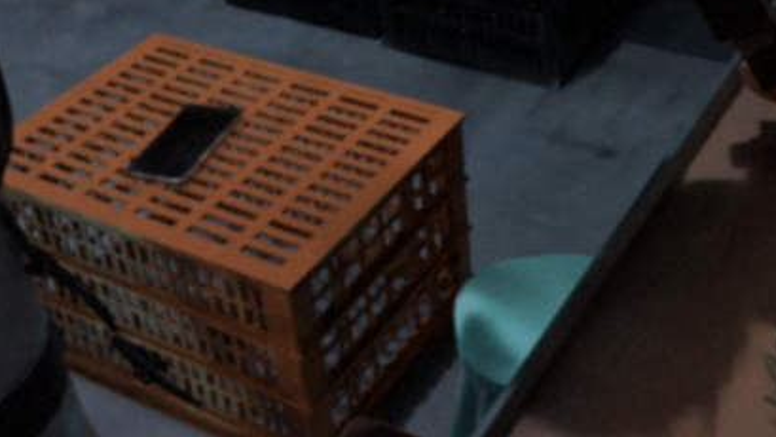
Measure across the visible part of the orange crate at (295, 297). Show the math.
Actual span ≈ 43.5 cm
Opposite edges: (186, 425), (280, 64)
Span in pixels = √((280 - 186)² + (425 - 64)²) = 373 px
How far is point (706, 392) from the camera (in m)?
0.587
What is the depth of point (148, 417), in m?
1.432
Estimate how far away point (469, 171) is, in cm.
181.3
